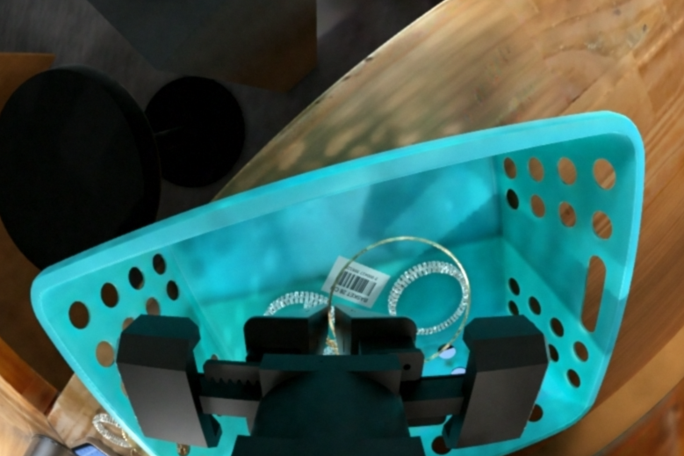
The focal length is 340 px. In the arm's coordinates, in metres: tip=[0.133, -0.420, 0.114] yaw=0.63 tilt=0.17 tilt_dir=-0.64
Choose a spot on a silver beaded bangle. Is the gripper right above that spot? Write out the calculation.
Silver beaded bangle: at (440, 269)
Where the gripper would land: (330, 281)
Error right in the image ≈ 0.078 m
Error up in the image ≈ 0.012 m
Image right, in the arm's axes = (cos(yaw), sin(yaw)) = (cos(0.63), sin(0.63)) = (0.808, 0.589)
Image up, in the arm's axes = (-sin(yaw), cos(yaw)) = (-0.589, 0.808)
Move = error right · image right + error up · image up = 0.078 · (0.808, 0.589) + 0.012 · (-0.589, 0.808) = (0.056, 0.056) m
Target = tip + move = (0.133, -0.420) + (0.056, 0.056) = (0.189, -0.364) m
Distance to move = √(0.056² + 0.056²) = 0.079 m
Lined up (within 0.02 m)? 0.079 ≥ 0.02, so no
